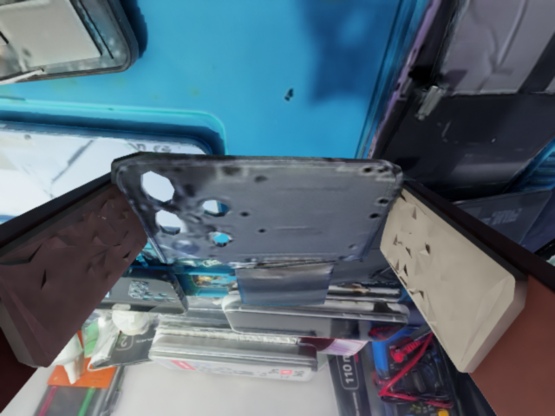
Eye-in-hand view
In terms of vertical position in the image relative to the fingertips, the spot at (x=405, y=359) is further down.
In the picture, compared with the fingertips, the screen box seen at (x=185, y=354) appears lower.
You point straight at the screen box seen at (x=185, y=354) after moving 0.098 m to the left and 0.235 m down.
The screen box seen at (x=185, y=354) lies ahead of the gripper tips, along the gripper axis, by 0.114 m.
